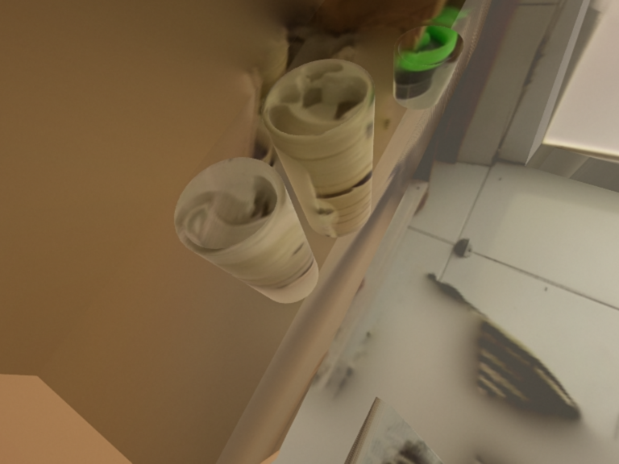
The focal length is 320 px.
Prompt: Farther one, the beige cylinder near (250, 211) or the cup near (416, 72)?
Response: The cup.

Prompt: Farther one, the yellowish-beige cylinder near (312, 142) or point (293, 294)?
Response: Point (293, 294).

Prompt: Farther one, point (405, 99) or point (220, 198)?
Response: Point (405, 99).

